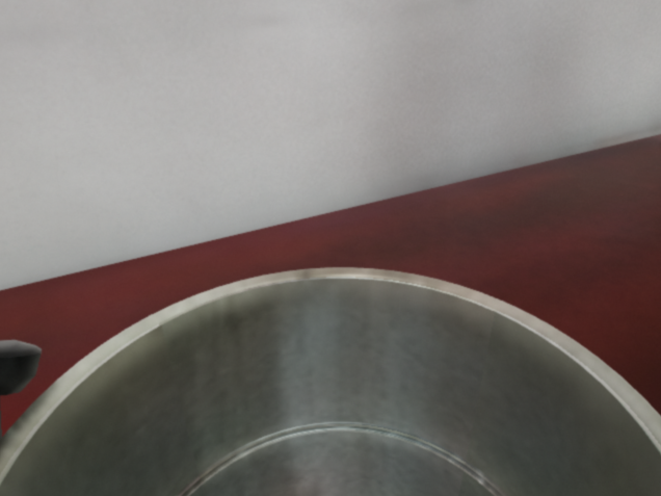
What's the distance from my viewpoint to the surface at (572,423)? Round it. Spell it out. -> eight centimetres
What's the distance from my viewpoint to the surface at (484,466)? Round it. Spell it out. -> ten centimetres
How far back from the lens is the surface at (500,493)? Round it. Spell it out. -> ten centimetres
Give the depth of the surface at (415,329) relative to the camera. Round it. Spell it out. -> ten centimetres
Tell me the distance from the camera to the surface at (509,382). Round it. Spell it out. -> nine centimetres
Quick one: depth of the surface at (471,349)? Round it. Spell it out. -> nine centimetres
